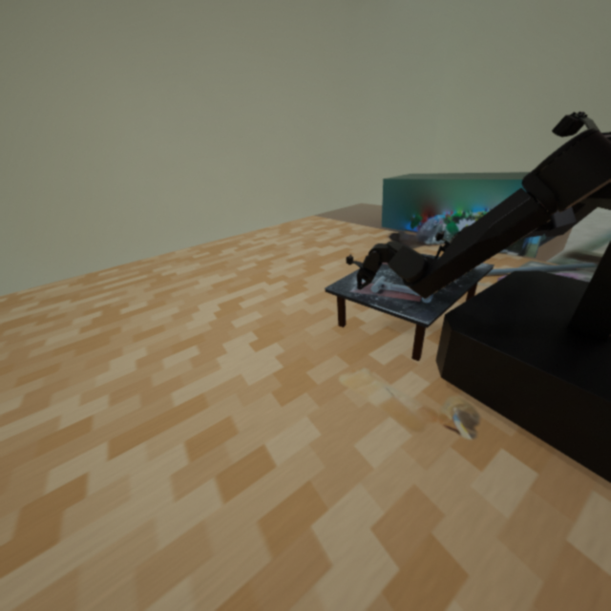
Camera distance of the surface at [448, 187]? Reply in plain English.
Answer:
Roughly 203.9 cm.
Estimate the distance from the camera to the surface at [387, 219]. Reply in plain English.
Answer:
Close to 263.4 cm.
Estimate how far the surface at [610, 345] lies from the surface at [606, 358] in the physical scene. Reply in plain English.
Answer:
Around 6.8 cm, point to point.
